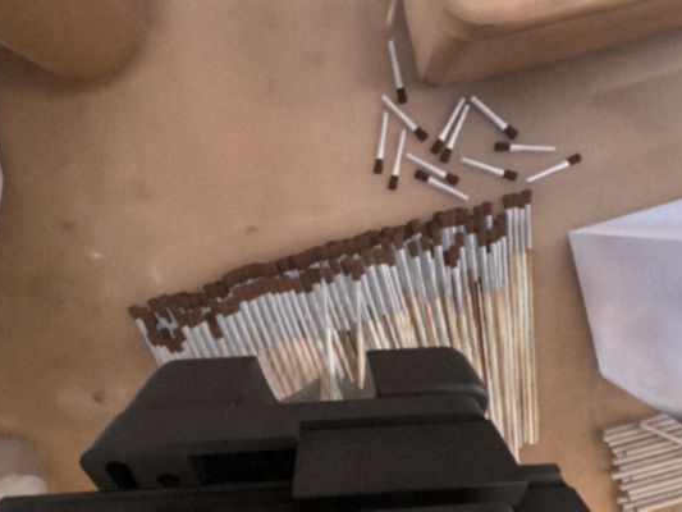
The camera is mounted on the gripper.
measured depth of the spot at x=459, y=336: 16.5 cm
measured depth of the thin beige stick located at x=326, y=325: 14.4 cm
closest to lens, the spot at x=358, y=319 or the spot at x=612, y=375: The spot at x=358, y=319
